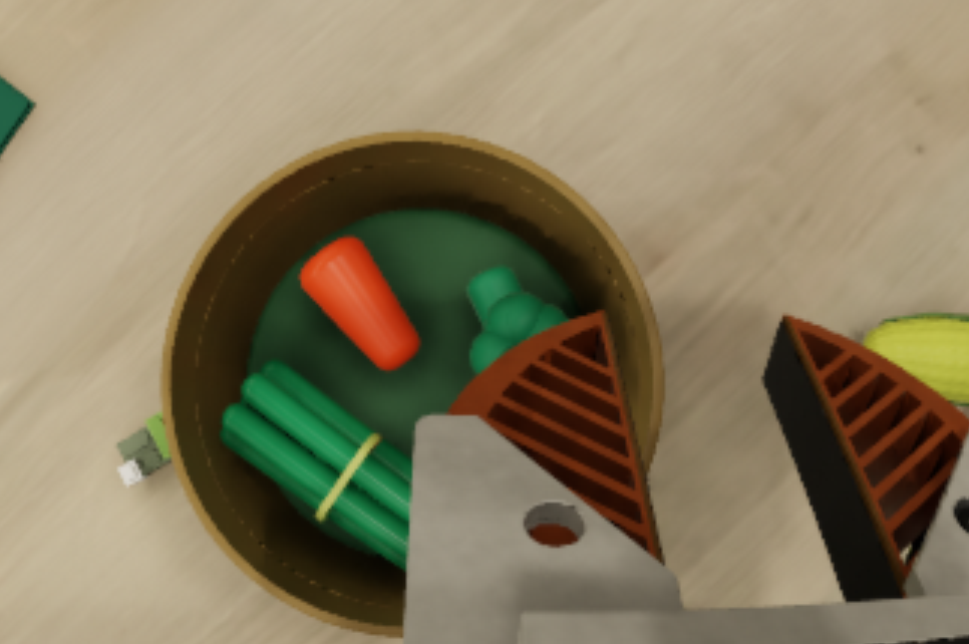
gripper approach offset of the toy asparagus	2.3 cm.
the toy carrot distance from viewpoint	24.5 cm.
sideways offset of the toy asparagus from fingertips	Left: 9.4 cm.
